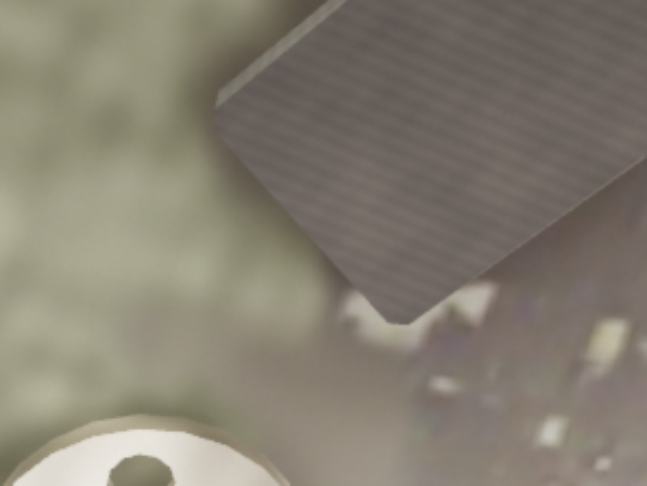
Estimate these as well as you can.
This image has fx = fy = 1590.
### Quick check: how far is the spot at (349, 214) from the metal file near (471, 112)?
10 mm

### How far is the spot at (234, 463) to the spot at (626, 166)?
34 mm

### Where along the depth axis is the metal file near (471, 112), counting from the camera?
102 mm

